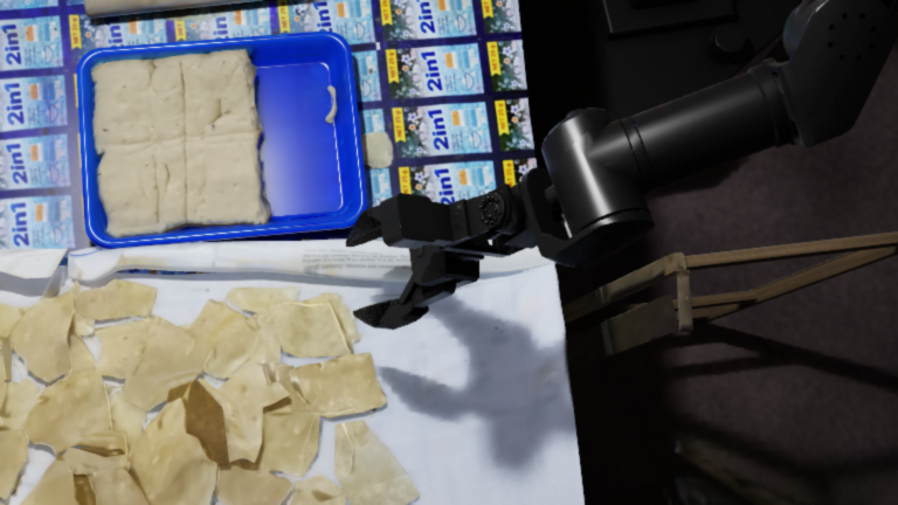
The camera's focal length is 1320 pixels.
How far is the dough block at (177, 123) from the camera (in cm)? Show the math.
Real size ≈ 21.3 cm
Opposite edges: (171, 56), (187, 226)
Size in the image = √((187 − 171)² + (226 − 56)²) = 171 px
Distance = focal length × real size / size in the image = 1320 × 21.3 / 171 = 164.4 cm
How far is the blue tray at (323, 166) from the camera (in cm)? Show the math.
Real size ≈ 32.9 cm
Opposite edges: (80, 150), (359, 128)
Size in the image = √((359 − 80)² + (150 − 128)²) = 280 px
Distance = focal length × real size / size in the image = 1320 × 32.9 / 280 = 155.1 cm
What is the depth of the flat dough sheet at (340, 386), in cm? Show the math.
Real size ≈ 9.3 cm
Opposite edges: (299, 396), (377, 378)
Size in the image = √((377 − 299)² + (396 − 378)²) = 80 px
Distance = focal length × real size / size in the image = 1320 × 9.3 / 80 = 153.5 cm
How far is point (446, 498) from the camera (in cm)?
150.9
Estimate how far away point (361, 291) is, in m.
1.56
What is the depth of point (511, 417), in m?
1.54
